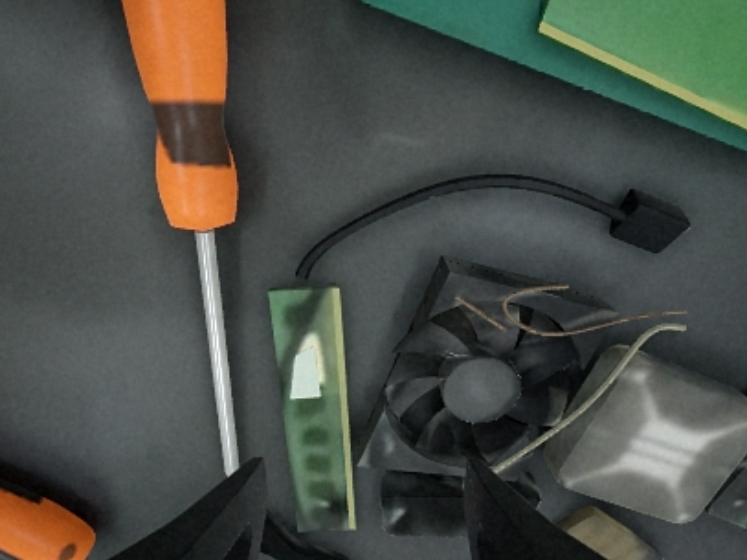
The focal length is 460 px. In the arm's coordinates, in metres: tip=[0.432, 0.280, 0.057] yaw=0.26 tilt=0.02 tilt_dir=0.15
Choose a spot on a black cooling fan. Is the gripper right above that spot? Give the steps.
Black cooling fan: pixel (463, 366)
Spot straight below the gripper: (364, 323)
Offset right in the image ≈ 0.042 m
Offset up in the image ≈ -0.011 m
Image right, in the arm's axes = (cos(yaw), sin(yaw)) = (cos(0.26), sin(0.26)) = (0.966, 0.257)
Image up, in the arm's axes = (-sin(yaw), cos(yaw)) = (-0.257, 0.966)
Move = offset right · image right + offset up · image up = 0.042 · (0.966, 0.257) + (-0.011) · (-0.257, 0.966) = (0.043, 0.000) m
Target = tip + move = (0.432, 0.280) + (0.043, 0.000) = (0.475, 0.280) m
Length of the move = √(0.043² + 0.000²) = 0.043 m
Lined up (within 0.02 m)? 0.043 ≥ 0.02, so no
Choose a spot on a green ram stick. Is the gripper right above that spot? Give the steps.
Green ram stick: pixel (301, 360)
Spot straight below the gripper: (364, 323)
Offset right in the image ≈ -0.027 m
Offset up in the image ≈ -0.016 m
Image right, in the arm's axes = (cos(yaw), sin(yaw)) = (cos(0.26), sin(0.26)) = (0.966, 0.257)
Image up, in the arm's axes = (-sin(yaw), cos(yaw)) = (-0.257, 0.966)
Move = offset right · image right + offset up · image up = -0.027 · (0.966, 0.257) + (-0.016) · (-0.257, 0.966) = (-0.022, -0.022) m
Target = tip + move = (0.432, 0.280) + (-0.022, -0.022) = (0.410, 0.258) m
Length of the move = √((-0.022)² + (-0.022)²) = 0.031 m
Lined up (within 0.02 m)? 0.031 ≥ 0.02, so no
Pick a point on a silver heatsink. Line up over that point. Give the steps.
Silver heatsink: pixel (621, 450)
Spot straight below the gripper: (364, 323)
Offset right in the image ≈ 0.115 m
Offset up in the image ≈ -0.053 m
Image right, in the arm's axes = (cos(yaw), sin(yaw)) = (cos(0.26), sin(0.26)) = (0.966, 0.257)
Image up, in the arm's axes = (-sin(yaw), cos(yaw)) = (-0.257, 0.966)
Move = offset right · image right + offset up · image up = 0.115 · (0.966, 0.257) + (-0.053) · (-0.257, 0.966) = (0.125, -0.022) m
Target = tip + move = (0.432, 0.280) + (0.125, -0.022) = (0.557, 0.258) m
Length of the move = √(0.125² + (-0.022)²) = 0.127 m
Already lined up (within 0.02 m)? 0.127 ≥ 0.02, so no
